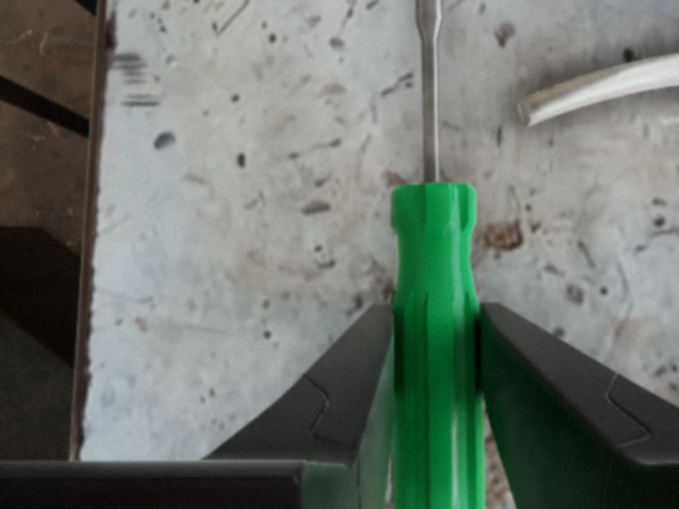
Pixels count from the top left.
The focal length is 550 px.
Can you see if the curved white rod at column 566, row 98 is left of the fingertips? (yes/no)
No
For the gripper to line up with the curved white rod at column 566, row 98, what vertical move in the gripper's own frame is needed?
Offset is 0.04 m up.
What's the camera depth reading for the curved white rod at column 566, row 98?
About 0.12 m from the camera.
